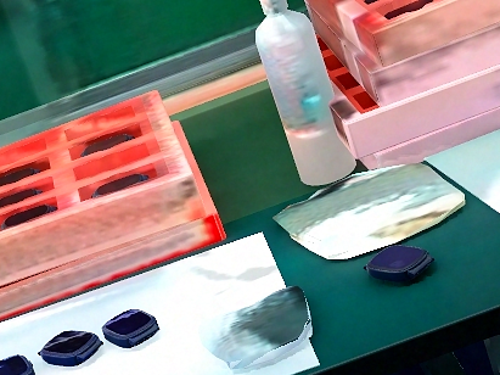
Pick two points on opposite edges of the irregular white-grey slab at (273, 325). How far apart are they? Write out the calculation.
Real size ≈ 9.0 cm
Edges: (210, 351), (309, 311)
Size in pixels = √((309 - 210)² + (351 - 311)²) = 107 px
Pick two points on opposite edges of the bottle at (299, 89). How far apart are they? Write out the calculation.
Real size ≈ 5.6 cm
Edges: (273, 98), (329, 80)
Size in pixels = √((329 - 273)² + (98 - 80)²) = 59 px
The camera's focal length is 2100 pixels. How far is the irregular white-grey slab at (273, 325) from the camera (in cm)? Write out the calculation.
Distance from the camera = focal length · real size / size in pixels = 2100 · 9.0 / 107 = 176.6 cm
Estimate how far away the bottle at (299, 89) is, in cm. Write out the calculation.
Distance from the camera = focal length · real size / size in pixels = 2100 · 5.6 / 59 = 199.3 cm
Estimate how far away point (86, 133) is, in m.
2.244
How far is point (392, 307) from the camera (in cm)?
175.1
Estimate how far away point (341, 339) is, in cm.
173.3
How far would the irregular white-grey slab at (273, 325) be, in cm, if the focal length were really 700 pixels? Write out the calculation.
Distance from the camera = focal length · real size / size in pixels = 700 · 9.0 / 107 = 58.9 cm
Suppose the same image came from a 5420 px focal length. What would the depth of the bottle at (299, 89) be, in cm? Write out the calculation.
Distance from the camera = focal length · real size / size in pixels = 5420 · 5.6 / 59 = 514.4 cm
